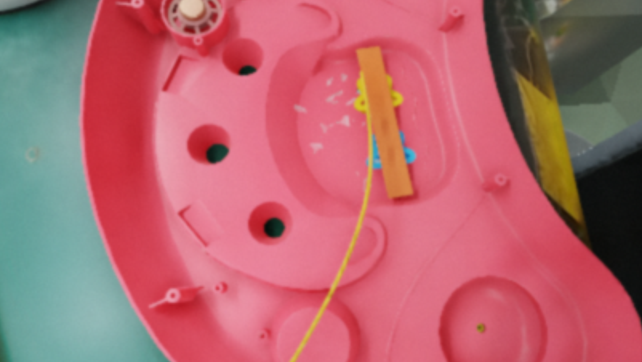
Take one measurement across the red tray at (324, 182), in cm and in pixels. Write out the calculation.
Physical size ≈ 19.5 cm
Endpoints: (99, 233), (515, 140)
Apparent size = √((515 - 99)² + (233 - 140)²) = 426 px
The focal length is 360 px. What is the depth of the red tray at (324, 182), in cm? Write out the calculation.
Distance from the camera = focal length × physical size / apparent size = 360 × 19.5 / 426 = 16.5 cm
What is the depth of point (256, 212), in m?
0.177
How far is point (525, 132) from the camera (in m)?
0.216
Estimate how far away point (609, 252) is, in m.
0.353
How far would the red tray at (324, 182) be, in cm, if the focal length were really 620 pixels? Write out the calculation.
Distance from the camera = focal length × physical size / apparent size = 620 × 19.5 / 426 = 28.4 cm
